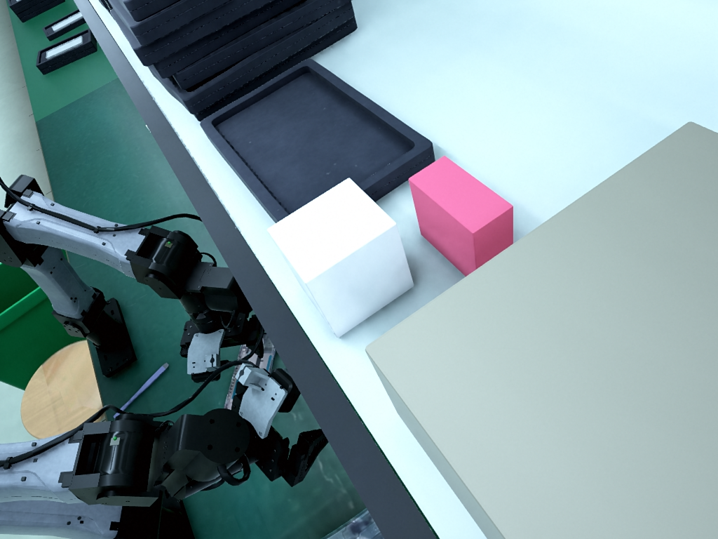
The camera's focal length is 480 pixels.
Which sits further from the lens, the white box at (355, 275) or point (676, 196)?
the white box at (355, 275)
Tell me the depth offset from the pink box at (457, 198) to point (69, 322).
59.0 cm
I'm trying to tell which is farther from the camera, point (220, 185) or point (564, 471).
point (220, 185)
